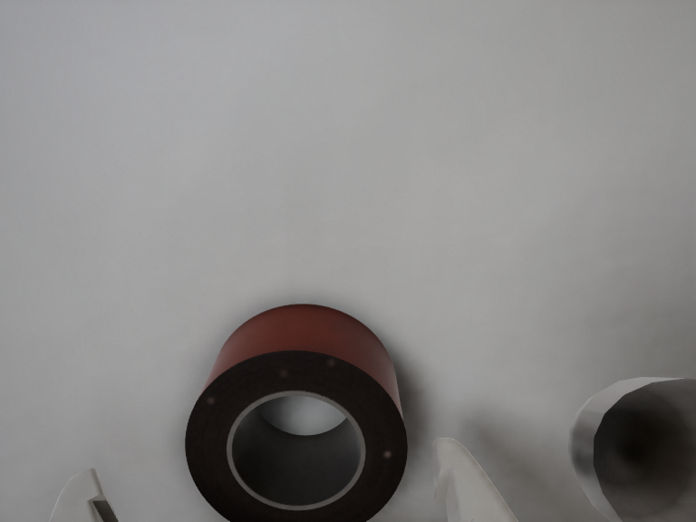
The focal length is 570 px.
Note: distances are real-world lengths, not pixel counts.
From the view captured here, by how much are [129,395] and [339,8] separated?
0.330 feet

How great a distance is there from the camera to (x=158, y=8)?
114 millimetres

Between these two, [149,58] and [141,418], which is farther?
[141,418]

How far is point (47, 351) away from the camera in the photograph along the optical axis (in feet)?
0.445

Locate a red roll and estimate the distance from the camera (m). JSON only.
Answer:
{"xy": [356, 365], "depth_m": 0.110}

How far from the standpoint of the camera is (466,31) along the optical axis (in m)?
0.116

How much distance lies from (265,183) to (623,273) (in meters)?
0.083

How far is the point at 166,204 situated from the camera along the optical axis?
0.125 metres

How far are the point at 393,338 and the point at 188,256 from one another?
0.051m

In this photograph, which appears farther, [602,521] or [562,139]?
[602,521]

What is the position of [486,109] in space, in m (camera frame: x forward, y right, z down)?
(0.120, 0.029, -0.032)

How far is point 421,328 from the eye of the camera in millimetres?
134

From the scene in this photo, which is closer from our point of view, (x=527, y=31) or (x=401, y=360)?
(x=527, y=31)

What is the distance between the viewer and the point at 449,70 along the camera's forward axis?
0.118 metres

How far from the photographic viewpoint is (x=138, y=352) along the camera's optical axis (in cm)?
13.6

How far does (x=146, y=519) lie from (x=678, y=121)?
15.8cm

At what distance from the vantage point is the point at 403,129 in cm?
12.1

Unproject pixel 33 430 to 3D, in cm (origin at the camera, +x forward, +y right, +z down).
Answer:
(14.2, -7.7, 4.2)
